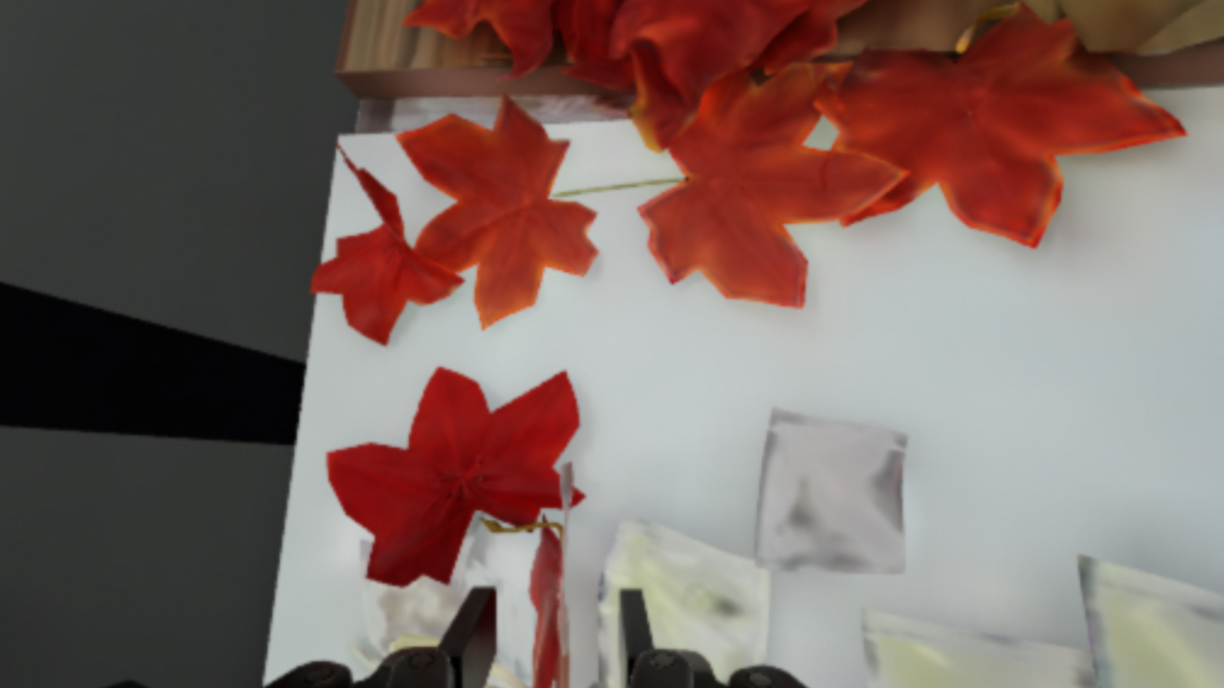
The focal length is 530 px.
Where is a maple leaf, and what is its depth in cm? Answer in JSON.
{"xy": [1081, 100], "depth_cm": 23.2}
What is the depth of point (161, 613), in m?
1.25
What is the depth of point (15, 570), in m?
1.37
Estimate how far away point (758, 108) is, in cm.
26.8
